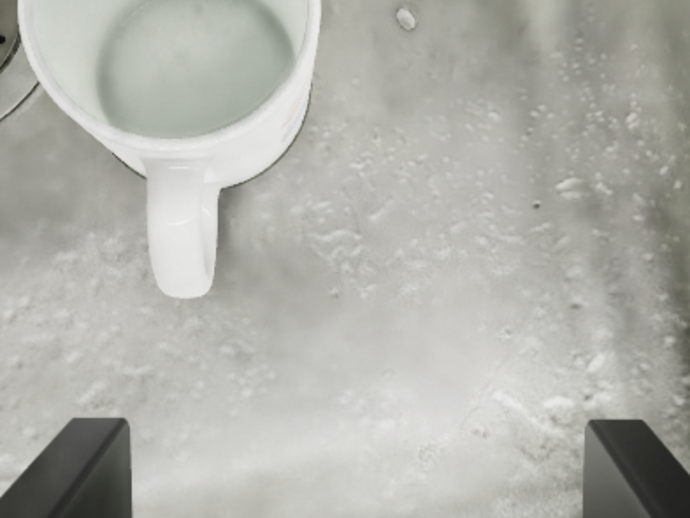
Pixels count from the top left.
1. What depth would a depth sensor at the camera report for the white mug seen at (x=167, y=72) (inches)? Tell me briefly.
9.7 in, roughly.
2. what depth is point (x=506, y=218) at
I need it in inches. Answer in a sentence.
Point (x=506, y=218) sits about 13.6 in away.
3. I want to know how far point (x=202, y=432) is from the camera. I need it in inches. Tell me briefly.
Roughly 13.1 in.
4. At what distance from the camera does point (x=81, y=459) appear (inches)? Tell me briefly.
4.0 in from the camera.
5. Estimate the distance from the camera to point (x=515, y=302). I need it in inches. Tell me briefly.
Looks like 13.6 in.
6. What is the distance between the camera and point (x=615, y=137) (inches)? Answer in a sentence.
That's 13.4 in.
